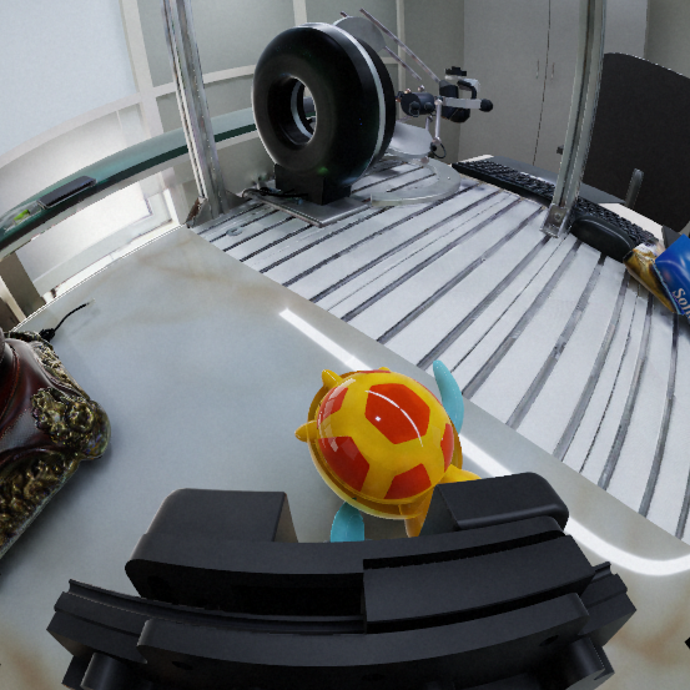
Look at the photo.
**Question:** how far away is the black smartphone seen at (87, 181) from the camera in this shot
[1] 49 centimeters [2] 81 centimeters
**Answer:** 2

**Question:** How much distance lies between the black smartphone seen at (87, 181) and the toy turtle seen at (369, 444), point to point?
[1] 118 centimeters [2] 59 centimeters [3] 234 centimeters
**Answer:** 1

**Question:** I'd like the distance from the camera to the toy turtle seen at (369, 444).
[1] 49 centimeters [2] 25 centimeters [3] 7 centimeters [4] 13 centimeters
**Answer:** 4

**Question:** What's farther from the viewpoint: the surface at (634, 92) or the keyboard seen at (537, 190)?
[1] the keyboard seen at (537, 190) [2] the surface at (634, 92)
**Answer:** 2

